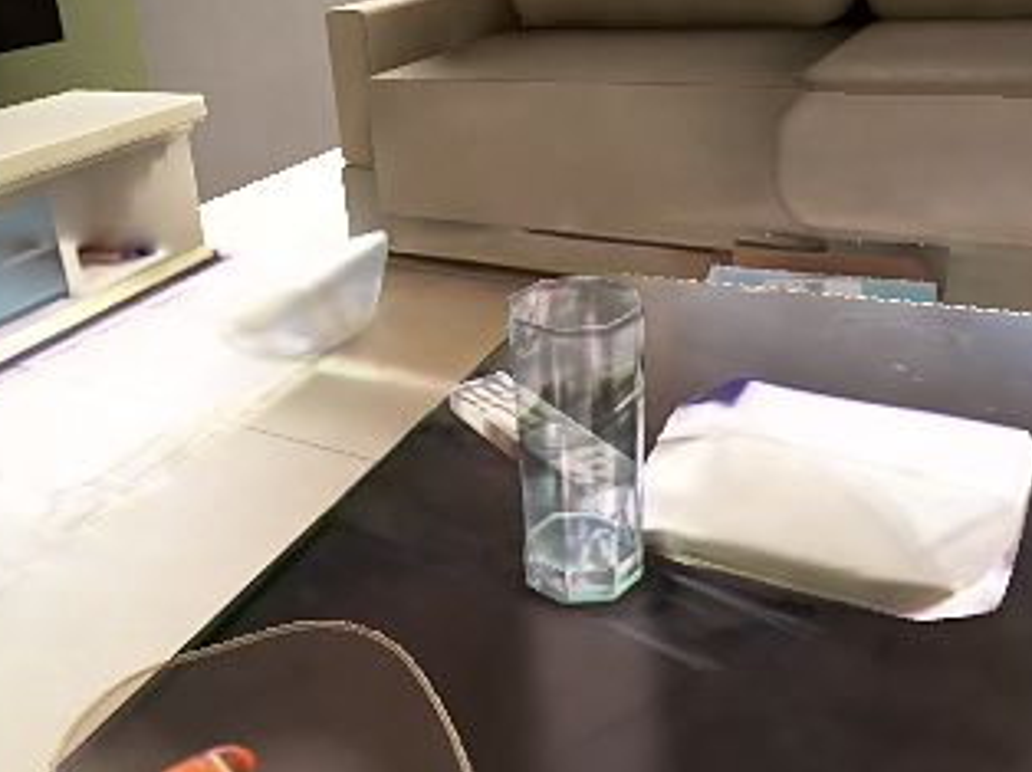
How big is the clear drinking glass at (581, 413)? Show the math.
Physical span ≈ 15.9 cm
Edges: (572, 275), (594, 600)
Span in pixels = √((594 − 572)² + (600 − 275)²) = 326 px
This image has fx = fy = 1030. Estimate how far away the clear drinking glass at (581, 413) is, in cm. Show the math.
Distance from the camera = focal length × physical span / span in pixels = 1030 × 15.9 / 326 = 50.2 cm
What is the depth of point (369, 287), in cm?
188.7
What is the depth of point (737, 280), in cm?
146.1
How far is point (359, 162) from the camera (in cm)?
211.7
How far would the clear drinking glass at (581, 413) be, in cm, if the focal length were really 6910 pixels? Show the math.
Distance from the camera = focal length × physical span / span in pixels = 6910 × 15.9 / 326 = 337.0 cm
